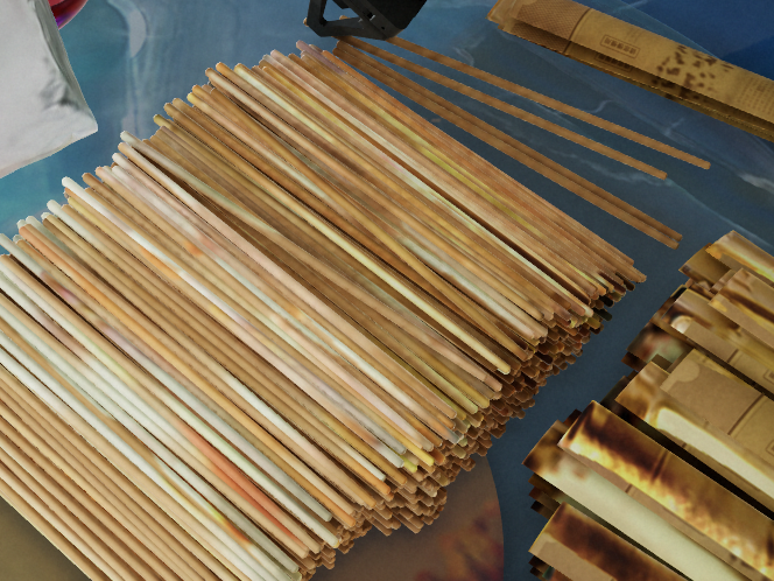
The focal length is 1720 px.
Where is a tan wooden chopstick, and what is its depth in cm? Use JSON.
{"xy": [521, 147], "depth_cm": 110.0}
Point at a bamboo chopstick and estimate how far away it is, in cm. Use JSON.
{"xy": [512, 347], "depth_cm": 93.3}
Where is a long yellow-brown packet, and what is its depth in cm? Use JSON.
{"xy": [653, 60], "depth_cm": 112.2}
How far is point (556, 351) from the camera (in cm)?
96.4
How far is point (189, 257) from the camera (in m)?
0.98
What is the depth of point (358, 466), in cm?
90.6
